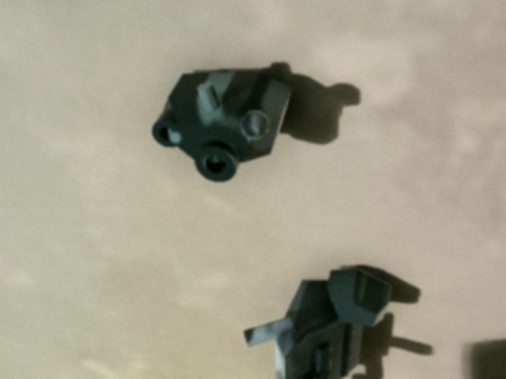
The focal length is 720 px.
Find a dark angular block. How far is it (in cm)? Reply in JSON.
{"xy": [306, 330], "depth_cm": 11.6}
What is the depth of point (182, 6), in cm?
9.8
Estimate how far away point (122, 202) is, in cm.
12.6
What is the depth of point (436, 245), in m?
0.115
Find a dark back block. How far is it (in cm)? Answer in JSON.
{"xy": [252, 115], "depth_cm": 9.2}
